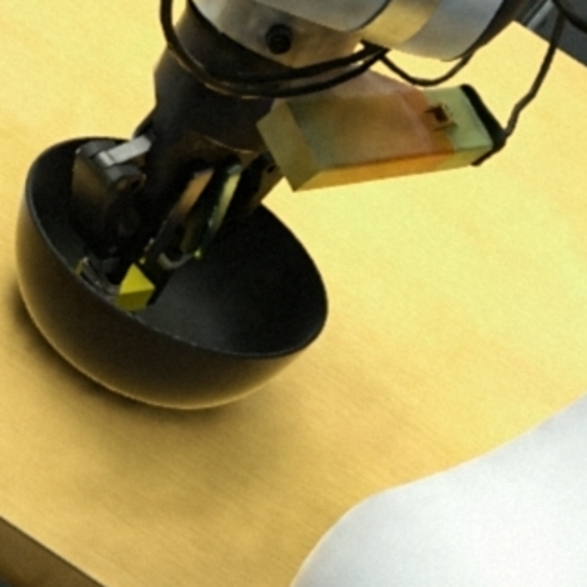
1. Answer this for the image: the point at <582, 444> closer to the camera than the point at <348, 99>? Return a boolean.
true
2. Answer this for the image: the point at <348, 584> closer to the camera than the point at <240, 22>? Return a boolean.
true
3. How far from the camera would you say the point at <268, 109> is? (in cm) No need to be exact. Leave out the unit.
91
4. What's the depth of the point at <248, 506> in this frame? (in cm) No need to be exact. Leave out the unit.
95
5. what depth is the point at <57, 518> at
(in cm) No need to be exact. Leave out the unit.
88
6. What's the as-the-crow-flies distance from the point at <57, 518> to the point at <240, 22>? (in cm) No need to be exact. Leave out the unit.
24
